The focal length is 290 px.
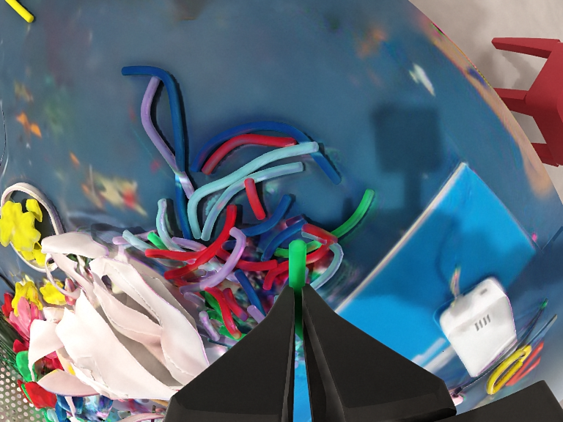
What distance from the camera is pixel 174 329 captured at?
0.173 meters

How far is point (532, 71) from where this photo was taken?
843mm

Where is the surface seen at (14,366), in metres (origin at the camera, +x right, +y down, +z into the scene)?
(-0.382, 0.223, 0.237)

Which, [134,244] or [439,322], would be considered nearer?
[134,244]

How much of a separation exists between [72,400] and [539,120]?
1164mm

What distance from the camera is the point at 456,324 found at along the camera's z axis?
0.200 metres

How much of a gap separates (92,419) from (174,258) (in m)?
0.300

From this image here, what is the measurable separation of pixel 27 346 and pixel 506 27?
1.721 meters

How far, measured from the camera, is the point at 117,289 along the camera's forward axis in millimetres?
187

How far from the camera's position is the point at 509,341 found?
0.741 feet

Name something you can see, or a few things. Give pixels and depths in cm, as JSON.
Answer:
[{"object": "red pipe cleaner", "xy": [218, 154], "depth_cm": 17.4}, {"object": "pale teal pipe cleaner", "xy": [207, 234], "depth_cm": 19.6}, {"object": "green pipe cleaner", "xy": [362, 210], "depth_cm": 18.9}, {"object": "light purple pipe cleaner", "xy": [147, 99], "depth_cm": 15.8}]

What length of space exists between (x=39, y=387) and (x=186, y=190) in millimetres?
315

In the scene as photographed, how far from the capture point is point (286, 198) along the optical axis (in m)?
0.182

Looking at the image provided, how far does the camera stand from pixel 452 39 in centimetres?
83.3

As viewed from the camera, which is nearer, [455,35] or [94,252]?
[94,252]

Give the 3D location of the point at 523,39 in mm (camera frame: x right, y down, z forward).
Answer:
(881, -624, 643)

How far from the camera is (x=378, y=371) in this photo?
1.76 inches

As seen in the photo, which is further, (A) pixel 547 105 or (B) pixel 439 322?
(A) pixel 547 105
